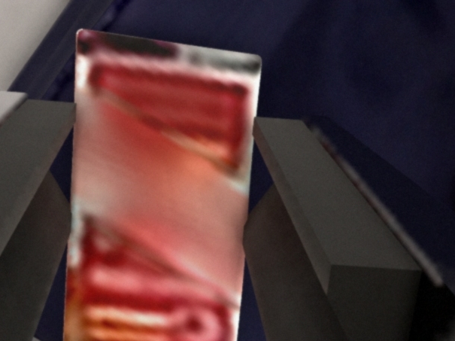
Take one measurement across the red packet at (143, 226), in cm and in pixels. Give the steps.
Physical size ≈ 2.8 cm
Endpoints: (71, 221), (242, 235)
Size in pixels = √((242 - 71)² + (235 - 221)²) = 172 px
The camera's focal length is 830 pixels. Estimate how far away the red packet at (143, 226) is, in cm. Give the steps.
Distance from the camera = focal length × physical size / size in pixels = 830 × 2.8 / 172 = 13.5 cm
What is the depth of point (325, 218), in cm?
8.0
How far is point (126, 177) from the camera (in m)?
0.133
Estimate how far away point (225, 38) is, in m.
0.166
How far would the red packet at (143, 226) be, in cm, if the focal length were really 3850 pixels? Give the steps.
Distance from the camera = focal length × physical size / size in pixels = 3850 × 2.8 / 172 = 62.7 cm
